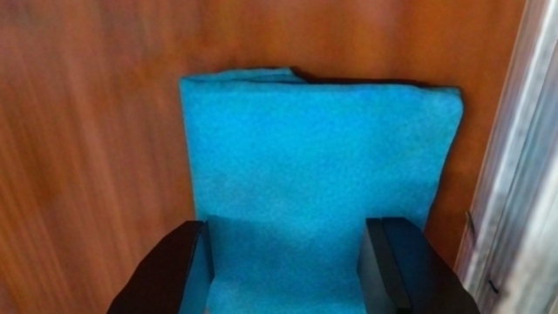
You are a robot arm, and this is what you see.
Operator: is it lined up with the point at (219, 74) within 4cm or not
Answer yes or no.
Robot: No
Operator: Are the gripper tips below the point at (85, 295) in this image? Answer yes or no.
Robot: No.
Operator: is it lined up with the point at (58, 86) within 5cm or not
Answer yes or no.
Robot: No
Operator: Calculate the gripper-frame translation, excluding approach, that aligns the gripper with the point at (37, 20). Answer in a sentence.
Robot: In the plane normal to the approach direction, the tool must move to align with the point at (37, 20) by 7cm left and 6cm up.
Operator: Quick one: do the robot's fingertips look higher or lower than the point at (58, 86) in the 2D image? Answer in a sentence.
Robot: The robot's fingertips are lower in the 2D image.
